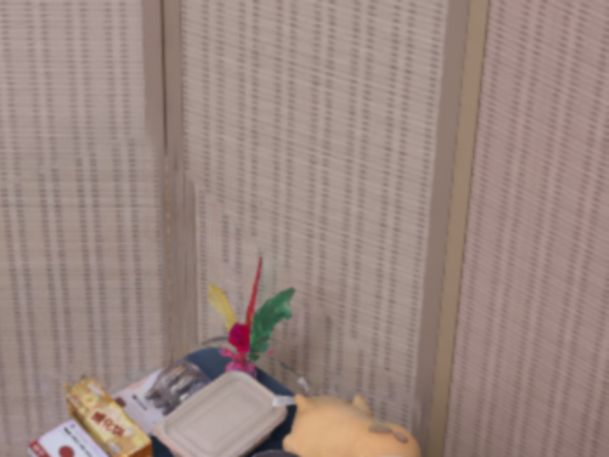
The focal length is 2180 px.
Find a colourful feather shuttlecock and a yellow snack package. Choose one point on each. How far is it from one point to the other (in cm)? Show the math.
Colourful feather shuttlecock: at (267, 311), depth ~ 337.3 cm
Yellow snack package: at (114, 431), depth ~ 326.0 cm
Gap in the image plane ~ 29.6 cm
Depth gap = 337.3 - 326.0 = 11.3 cm
Distance = sqrt(gap in the image plane**2 + depth gap**2) = sqrt(29.6**2 + 11.3**2) = 31.7 cm
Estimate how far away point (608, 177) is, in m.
3.018
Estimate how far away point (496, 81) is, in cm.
306.5
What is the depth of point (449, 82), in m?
3.120
